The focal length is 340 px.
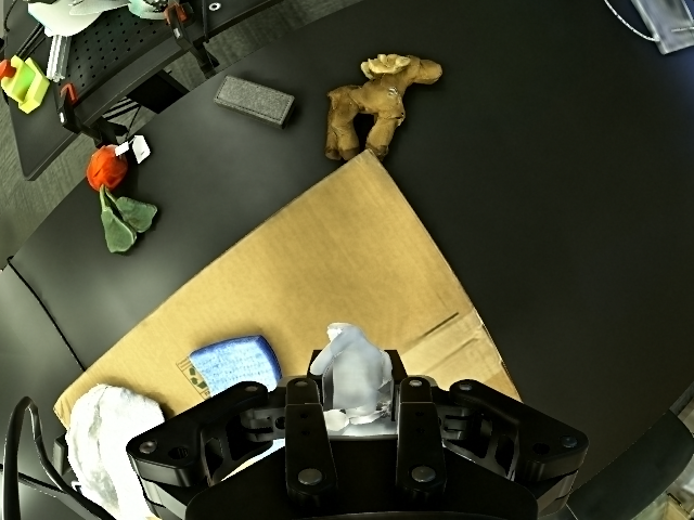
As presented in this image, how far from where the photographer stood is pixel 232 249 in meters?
0.26

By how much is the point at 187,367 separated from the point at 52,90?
600mm

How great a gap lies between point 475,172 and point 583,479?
2.737 feet

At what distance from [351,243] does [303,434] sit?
0.19m

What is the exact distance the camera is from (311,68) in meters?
0.49

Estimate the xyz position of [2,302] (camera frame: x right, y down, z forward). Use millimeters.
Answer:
(-841, 105, 525)

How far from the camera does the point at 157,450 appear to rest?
0.07 meters

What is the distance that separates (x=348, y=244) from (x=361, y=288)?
0.04 metres

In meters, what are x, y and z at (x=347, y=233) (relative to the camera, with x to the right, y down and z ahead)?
(0.000, -0.020, 0.261)

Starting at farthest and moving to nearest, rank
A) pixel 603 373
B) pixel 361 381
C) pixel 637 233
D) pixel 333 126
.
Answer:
pixel 603 373, pixel 637 233, pixel 333 126, pixel 361 381

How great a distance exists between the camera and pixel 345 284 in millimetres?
267

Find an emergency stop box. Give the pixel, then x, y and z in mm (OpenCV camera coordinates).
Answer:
(23,77), at (-596, -336, 358)

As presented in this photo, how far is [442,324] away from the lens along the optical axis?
0.27m

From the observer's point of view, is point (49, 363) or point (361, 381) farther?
point (49, 363)

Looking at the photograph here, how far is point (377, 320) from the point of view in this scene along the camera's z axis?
10.58 inches

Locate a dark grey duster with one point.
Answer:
[247, 98]

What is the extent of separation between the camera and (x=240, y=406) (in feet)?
0.35

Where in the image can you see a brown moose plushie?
[387, 103]

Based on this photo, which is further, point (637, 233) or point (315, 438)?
point (637, 233)

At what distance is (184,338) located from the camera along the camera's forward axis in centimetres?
26.9
